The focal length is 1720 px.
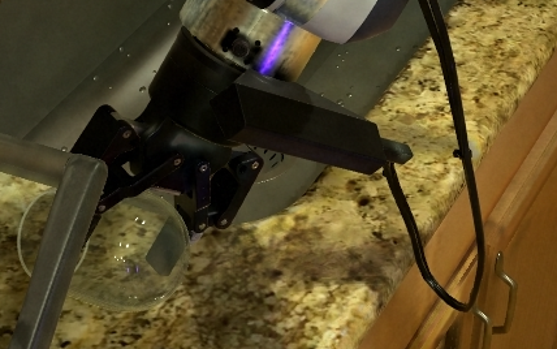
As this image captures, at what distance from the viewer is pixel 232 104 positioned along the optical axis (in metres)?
1.023

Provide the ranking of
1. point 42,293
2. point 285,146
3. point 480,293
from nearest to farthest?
point 42,293
point 285,146
point 480,293

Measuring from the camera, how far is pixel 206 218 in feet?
3.879

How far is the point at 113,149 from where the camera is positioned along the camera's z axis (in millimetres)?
1087

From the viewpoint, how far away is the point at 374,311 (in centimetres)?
124.7

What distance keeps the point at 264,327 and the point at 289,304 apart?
3.1 centimetres

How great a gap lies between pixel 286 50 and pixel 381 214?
27.2 centimetres

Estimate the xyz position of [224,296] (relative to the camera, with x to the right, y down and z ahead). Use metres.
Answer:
(-0.039, 0.088, 1.243)

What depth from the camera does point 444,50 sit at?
3.211 feet

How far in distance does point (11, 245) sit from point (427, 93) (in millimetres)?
388

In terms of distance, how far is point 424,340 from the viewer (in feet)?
4.956

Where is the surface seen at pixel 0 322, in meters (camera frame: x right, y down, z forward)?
(-0.196, 0.104, 1.213)

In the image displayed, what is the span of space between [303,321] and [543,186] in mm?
602

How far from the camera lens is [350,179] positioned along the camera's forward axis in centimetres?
135.7

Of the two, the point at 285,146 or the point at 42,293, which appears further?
the point at 285,146

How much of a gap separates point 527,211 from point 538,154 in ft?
0.194

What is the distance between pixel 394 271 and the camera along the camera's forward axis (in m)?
1.277

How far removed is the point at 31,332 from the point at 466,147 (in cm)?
30.6

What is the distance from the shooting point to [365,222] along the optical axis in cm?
131.5

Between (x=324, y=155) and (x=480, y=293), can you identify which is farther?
(x=480, y=293)

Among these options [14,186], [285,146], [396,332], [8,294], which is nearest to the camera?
[285,146]

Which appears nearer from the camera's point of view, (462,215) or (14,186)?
(14,186)

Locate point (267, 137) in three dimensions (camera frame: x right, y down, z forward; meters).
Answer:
(-0.007, -0.022, 1.034)
